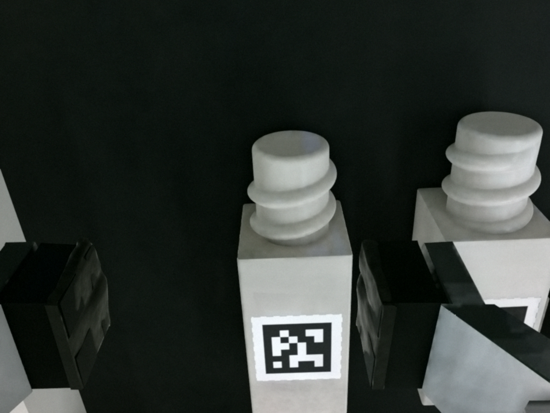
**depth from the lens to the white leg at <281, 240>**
Roughly 134 mm.

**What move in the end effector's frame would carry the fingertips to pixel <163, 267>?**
Left by 30 mm, down by 48 mm, forward by 63 mm.

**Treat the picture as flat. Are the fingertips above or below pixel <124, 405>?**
Above.

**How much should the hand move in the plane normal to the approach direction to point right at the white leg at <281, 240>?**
Right by 9 mm, down by 20 mm.

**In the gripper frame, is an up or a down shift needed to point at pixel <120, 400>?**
Down.

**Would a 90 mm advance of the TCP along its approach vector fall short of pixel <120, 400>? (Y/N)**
N.

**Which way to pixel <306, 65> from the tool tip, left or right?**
Right.

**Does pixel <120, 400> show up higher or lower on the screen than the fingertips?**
Lower.

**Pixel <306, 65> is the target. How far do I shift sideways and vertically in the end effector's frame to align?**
Right by 16 mm, up by 20 mm.

